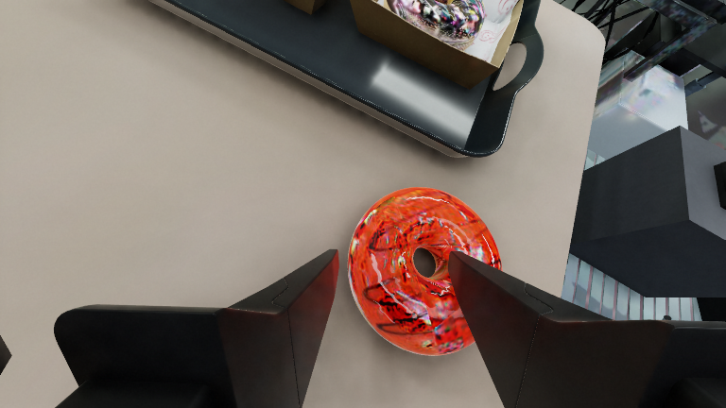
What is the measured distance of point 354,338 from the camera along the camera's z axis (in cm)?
13.3

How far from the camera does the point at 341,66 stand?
0.206 metres

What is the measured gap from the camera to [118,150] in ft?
0.485

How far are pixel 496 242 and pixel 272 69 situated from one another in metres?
0.225

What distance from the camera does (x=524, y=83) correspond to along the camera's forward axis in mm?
201

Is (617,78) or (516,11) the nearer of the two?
(516,11)

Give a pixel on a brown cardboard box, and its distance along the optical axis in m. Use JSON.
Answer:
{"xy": [456, 68], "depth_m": 0.207}

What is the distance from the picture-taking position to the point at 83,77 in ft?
0.530

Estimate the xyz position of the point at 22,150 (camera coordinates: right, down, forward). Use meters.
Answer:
(-0.201, -0.032, 0.138)

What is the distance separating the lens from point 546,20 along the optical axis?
1.013 feet

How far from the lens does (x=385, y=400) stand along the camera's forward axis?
125 mm

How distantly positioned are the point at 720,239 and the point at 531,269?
8.79 inches

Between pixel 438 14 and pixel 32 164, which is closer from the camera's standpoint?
pixel 32 164

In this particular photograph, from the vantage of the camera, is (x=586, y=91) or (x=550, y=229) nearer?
(x=550, y=229)

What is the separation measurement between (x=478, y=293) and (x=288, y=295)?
6.2 centimetres

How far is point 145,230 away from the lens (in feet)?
0.439

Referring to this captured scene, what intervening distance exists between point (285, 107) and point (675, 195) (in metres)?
0.395

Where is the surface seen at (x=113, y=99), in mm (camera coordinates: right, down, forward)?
(-171, -72, 160)
